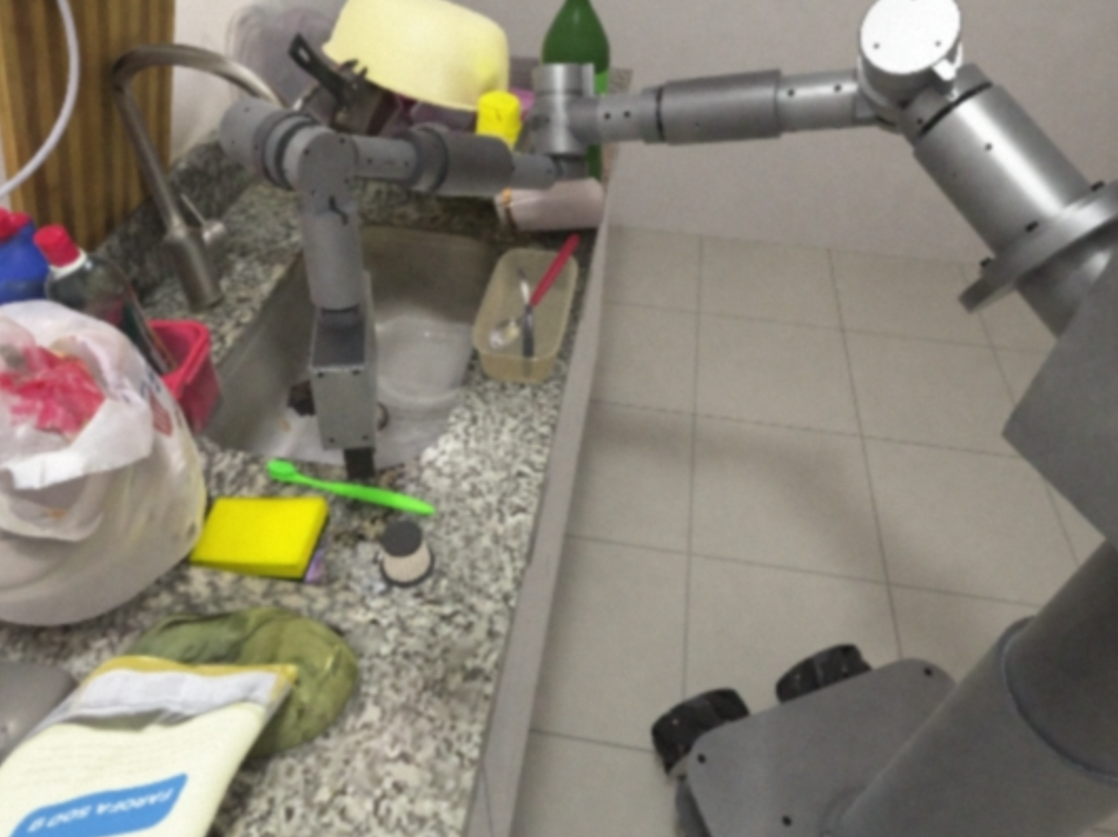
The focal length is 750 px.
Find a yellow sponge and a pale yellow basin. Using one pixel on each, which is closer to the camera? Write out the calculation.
Yellow sponge: at (292, 538), depth ≈ 68.3 cm
Pale yellow basin: at (395, 53), depth ≈ 109.7 cm
Comparison: 68.3 < 109.7
Closer to the camera: yellow sponge
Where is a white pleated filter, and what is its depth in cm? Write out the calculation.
Position in the image: (412, 557)
Edge pixels: (407, 521), (407, 588)
Size in pixels = 588 - 521 = 67 px
Physical size ≈ 6.2 cm
Depth = focal length · physical size / size in pixels = 750 · 6.2 / 67 = 69.4 cm
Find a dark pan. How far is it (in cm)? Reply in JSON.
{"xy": [370, 119], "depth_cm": 112.4}
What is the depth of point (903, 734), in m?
1.190
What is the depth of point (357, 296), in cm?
60.9
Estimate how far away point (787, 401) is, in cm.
213.3
